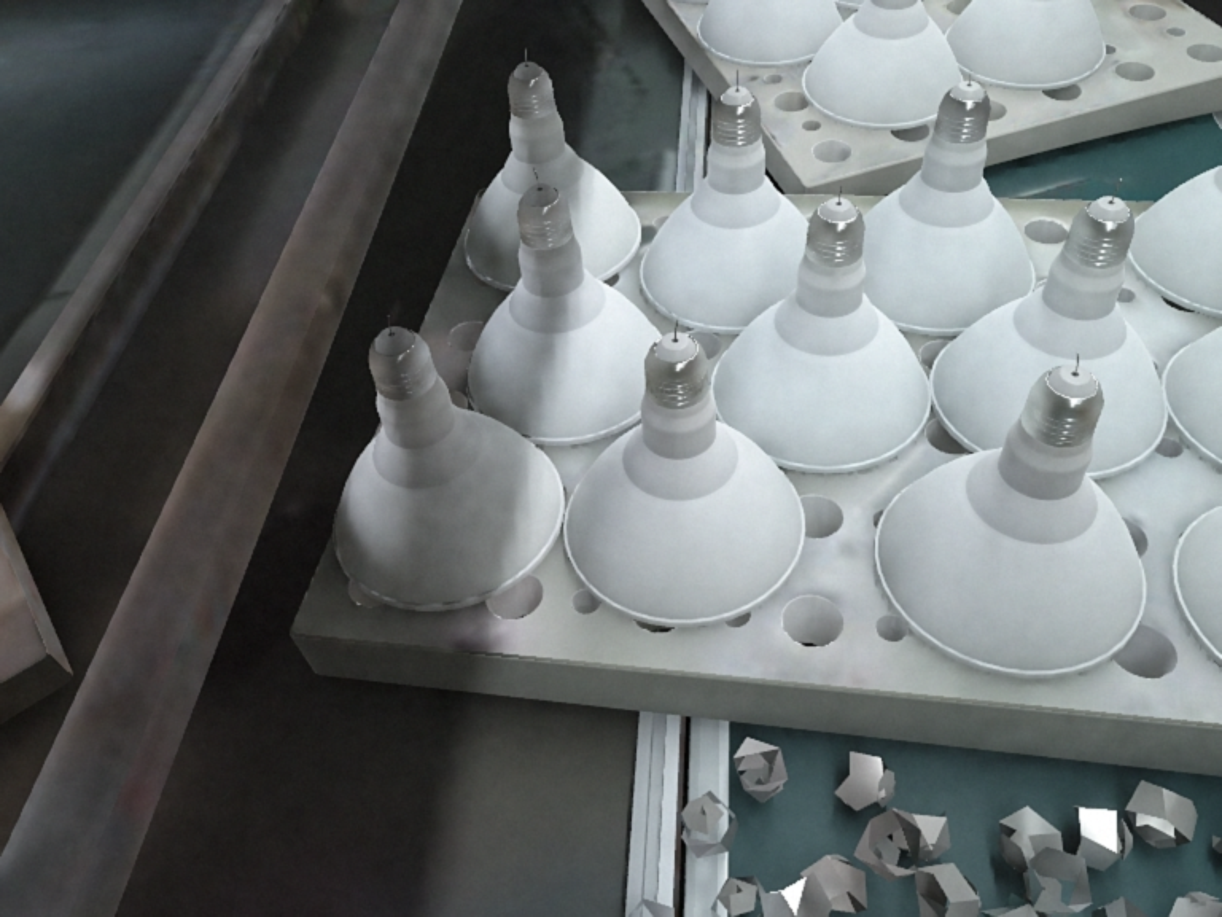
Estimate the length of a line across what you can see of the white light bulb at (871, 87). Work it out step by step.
Physical span ≈ 9.4 cm
Opposite edges: (837, 120), (936, 26)
Span in pixels = √((936 - 837)² + (120 - 26)²) = 137 px
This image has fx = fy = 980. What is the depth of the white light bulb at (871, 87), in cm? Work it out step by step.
Distance from the camera = focal length × physical span / span in pixels = 980 × 9.4 / 137 = 67.2 cm
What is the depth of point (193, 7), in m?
1.036
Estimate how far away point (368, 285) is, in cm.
71.5
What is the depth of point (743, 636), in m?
0.445
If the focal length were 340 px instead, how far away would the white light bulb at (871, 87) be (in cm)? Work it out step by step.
Distance from the camera = focal length × physical span / span in pixels = 340 × 9.4 / 137 = 23.3 cm
